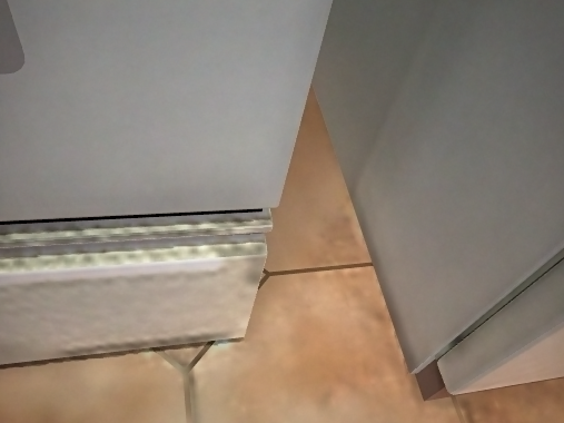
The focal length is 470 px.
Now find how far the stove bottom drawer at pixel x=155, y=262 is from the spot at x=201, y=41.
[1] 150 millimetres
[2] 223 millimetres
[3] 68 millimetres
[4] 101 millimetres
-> [2]
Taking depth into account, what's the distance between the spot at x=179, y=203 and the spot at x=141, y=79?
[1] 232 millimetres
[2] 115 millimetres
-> [2]
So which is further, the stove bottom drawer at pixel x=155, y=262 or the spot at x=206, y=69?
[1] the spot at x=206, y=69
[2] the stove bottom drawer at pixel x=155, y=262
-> [2]
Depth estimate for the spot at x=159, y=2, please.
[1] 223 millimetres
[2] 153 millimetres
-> [1]
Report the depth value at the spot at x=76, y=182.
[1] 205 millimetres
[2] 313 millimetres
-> [2]
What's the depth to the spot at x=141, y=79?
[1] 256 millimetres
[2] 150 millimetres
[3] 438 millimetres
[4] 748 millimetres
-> [1]
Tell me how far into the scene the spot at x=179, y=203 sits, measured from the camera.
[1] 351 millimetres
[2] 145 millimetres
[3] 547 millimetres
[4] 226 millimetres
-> [1]
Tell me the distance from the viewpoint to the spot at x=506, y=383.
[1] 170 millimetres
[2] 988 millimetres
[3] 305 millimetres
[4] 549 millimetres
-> [4]
